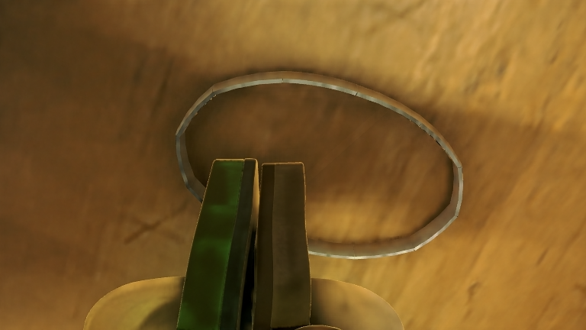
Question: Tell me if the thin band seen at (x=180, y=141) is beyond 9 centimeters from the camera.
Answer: yes

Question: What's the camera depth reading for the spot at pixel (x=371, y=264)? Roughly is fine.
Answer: about 14 centimeters

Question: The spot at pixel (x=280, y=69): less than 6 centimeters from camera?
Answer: no

